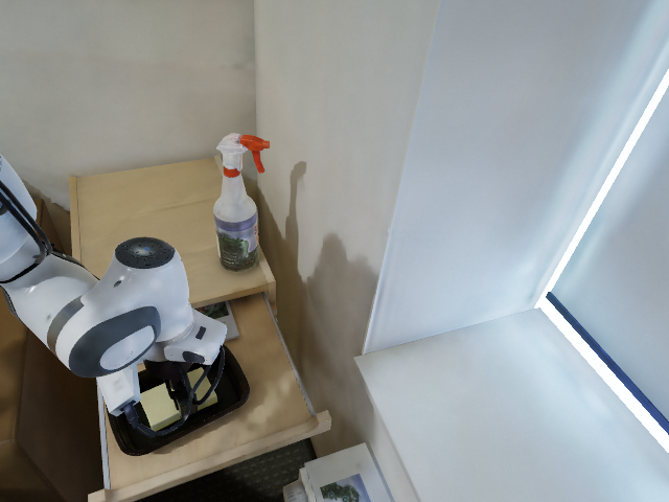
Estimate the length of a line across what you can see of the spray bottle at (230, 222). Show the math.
Real size ≈ 8.5 cm
Edges: (214, 223), (256, 221)
Apparent size = √((256 - 214)² + (223 - 221)²) = 42 px
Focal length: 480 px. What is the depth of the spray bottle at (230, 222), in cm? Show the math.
Depth = focal length · real size / apparent size = 480 · 8.5 / 42 = 97.1 cm
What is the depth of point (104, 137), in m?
1.221
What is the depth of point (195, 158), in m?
1.352
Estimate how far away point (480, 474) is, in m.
0.709
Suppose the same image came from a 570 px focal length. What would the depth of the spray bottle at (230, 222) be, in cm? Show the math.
Depth = focal length · real size / apparent size = 570 · 8.5 / 42 = 115.4 cm
